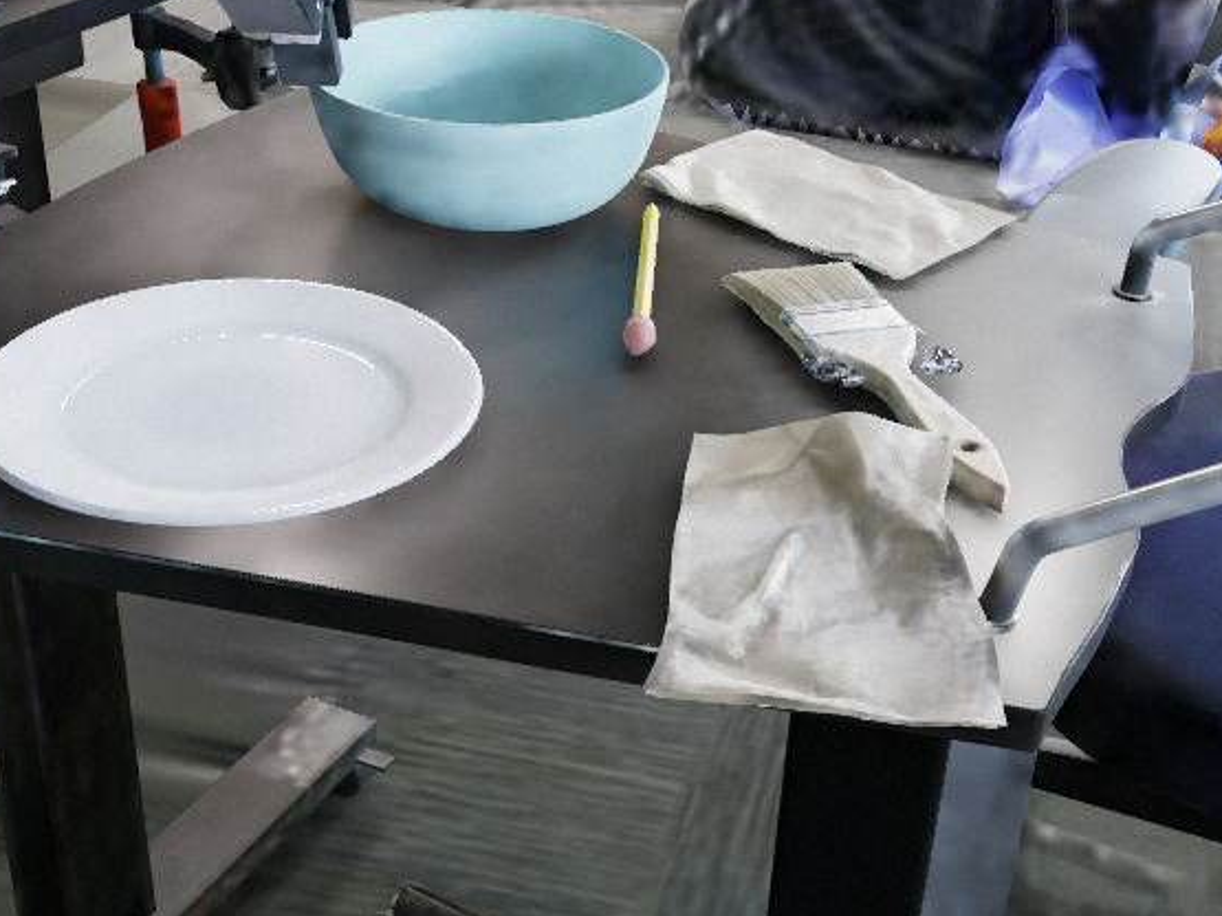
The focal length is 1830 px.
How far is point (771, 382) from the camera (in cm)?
75.2
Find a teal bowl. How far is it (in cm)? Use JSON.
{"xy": [531, 150], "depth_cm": 80.3}
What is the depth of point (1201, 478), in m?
0.573
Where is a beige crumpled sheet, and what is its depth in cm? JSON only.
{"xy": [817, 586], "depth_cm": 61.4}
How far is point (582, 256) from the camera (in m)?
0.846
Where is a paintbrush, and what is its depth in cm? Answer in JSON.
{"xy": [850, 324], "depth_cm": 77.0}
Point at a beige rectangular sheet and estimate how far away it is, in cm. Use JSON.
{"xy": [751, 192], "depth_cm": 91.7}
